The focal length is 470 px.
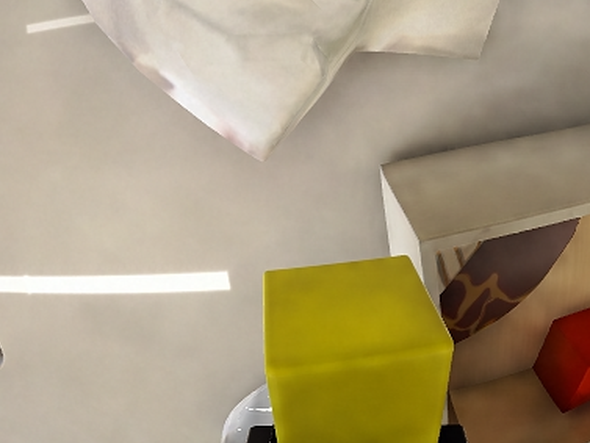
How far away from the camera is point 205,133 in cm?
17.0

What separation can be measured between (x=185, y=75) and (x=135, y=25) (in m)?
0.024

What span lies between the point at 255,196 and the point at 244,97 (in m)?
0.069

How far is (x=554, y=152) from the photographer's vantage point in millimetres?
149

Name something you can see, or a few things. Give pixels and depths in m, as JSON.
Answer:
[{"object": "red block", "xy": [579, 371], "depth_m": 0.179}, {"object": "yellow block", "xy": [330, 331], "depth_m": 0.075}]

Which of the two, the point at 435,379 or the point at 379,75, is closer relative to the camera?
the point at 435,379

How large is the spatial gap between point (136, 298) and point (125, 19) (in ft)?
0.396

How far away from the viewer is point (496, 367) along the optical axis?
0.218 meters

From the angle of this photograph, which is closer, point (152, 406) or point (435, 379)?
point (435, 379)

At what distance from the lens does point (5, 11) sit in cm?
14.7

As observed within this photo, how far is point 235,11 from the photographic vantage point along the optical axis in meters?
0.108

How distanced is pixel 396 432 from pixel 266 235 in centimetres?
11.8

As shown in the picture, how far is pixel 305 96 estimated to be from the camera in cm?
11.4

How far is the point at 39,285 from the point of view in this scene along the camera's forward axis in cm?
19.9

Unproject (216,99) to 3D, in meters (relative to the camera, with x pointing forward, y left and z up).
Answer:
(0.120, 0.021, 0.031)

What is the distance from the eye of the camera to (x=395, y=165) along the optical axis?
17.1 cm

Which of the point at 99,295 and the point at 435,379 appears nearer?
the point at 435,379

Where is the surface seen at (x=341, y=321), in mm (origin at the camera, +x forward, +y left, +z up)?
(77, -8, -17)
